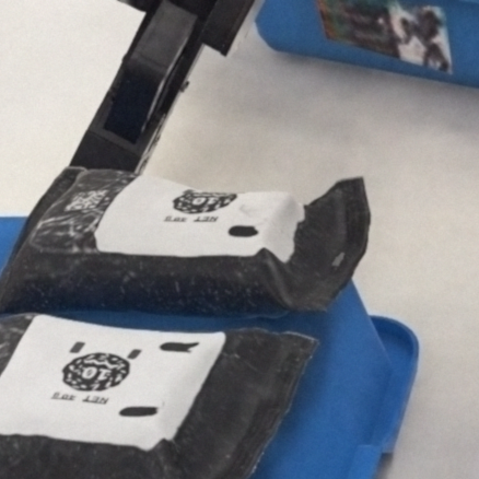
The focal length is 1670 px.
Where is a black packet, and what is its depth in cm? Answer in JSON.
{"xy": [196, 253], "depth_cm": 58.1}
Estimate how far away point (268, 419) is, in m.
0.513
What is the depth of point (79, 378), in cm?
52.0
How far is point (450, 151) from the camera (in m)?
0.835
